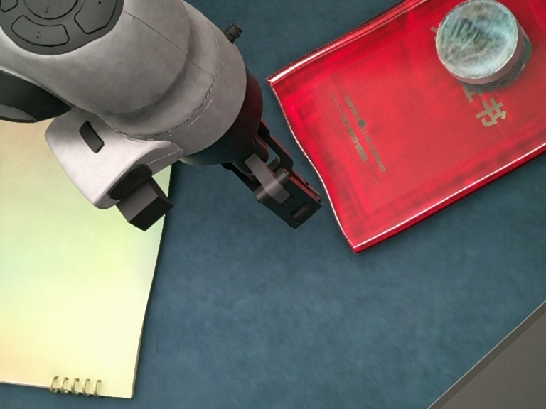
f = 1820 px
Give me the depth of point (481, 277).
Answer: 1.28 m, roughly.
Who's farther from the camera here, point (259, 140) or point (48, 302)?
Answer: Point (48, 302) lies farther out.
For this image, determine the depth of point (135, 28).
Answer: Close to 0.98 m.
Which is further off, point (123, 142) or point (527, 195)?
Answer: Point (527, 195) is further.
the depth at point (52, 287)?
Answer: I'd estimate 1.39 m.
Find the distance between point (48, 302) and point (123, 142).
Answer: About 0.32 m.
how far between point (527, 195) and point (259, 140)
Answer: 0.21 m
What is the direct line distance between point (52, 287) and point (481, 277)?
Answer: Looks like 0.34 m.
